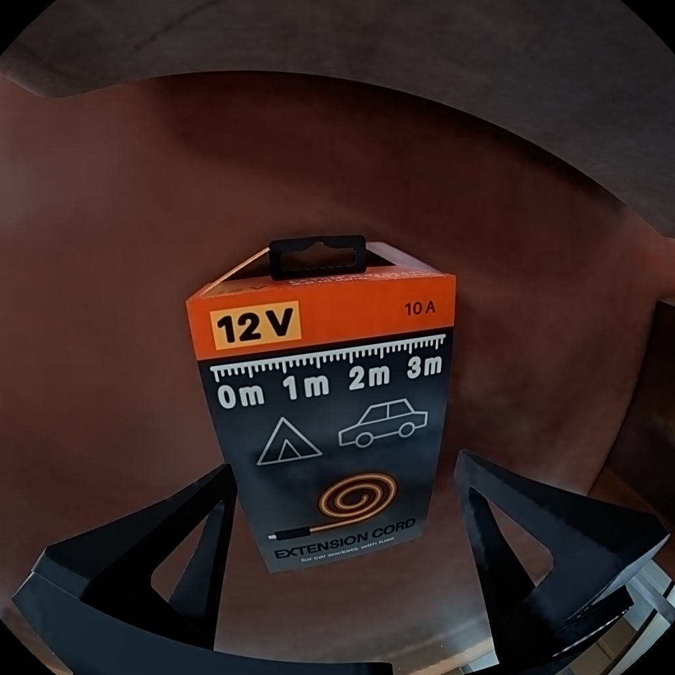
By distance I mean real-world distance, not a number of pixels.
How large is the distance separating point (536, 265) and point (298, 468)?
0.21 m

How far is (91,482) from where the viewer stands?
15.2cm

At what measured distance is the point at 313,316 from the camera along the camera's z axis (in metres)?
0.11

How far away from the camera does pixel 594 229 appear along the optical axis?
0.20 meters

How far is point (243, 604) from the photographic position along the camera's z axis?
0.764 ft

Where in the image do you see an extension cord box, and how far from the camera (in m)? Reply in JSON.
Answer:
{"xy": [317, 396], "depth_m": 0.117}

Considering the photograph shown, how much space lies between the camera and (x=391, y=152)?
14.2 cm

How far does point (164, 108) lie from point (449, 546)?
46.0 cm

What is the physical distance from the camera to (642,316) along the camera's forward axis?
0.900 feet

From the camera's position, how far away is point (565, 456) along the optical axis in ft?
0.98

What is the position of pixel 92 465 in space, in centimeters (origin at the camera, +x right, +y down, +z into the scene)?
(-17.1, 8.9, 14.9)

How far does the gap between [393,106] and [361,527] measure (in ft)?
0.79

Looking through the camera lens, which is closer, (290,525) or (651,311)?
(290,525)

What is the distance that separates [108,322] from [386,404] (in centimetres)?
14.9

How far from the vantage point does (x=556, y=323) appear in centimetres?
21.4

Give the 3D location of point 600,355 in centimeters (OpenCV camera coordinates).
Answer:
(30.0, 2.1, 25.5)

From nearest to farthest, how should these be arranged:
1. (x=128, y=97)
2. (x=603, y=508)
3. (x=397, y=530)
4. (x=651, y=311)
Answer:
1. (x=603, y=508)
2. (x=128, y=97)
3. (x=397, y=530)
4. (x=651, y=311)

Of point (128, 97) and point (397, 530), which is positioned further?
point (397, 530)
